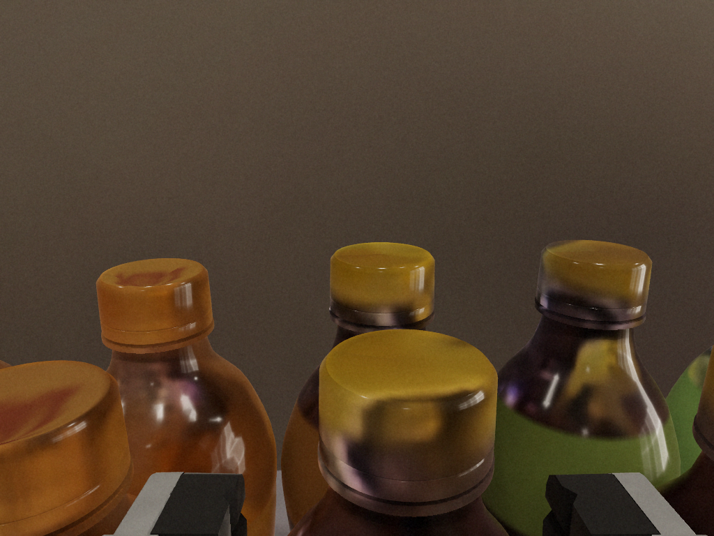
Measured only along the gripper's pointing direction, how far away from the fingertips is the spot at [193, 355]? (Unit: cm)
Counting only the direction the gripper points, the spot at [193, 355] is ahead of the jaw tips by 6.4 centimeters.

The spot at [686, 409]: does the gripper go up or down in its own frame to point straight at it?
To aim directly at the spot at [686, 409], the end effector must shift, in its own frame, down.

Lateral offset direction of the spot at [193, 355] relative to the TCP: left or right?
The lateral correction needed for the spot at [193, 355] is to the left.

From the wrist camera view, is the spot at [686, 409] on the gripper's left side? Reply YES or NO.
NO.

